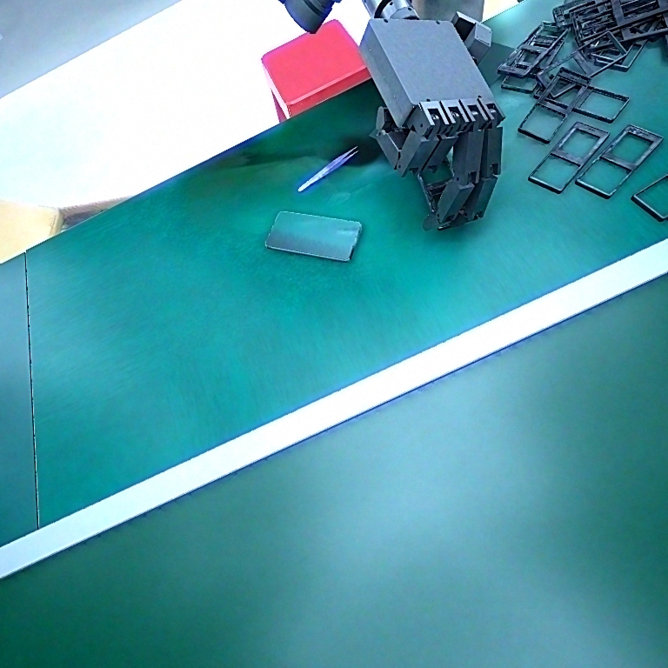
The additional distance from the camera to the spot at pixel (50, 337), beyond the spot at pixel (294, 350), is four inches.
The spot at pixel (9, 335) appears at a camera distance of twenty-seven inches.
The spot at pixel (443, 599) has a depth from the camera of sixteen inches.
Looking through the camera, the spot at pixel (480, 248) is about twenty-two inches away.
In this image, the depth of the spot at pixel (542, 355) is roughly nineteen inches.
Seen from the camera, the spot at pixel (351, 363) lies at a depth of twenty-one inches.
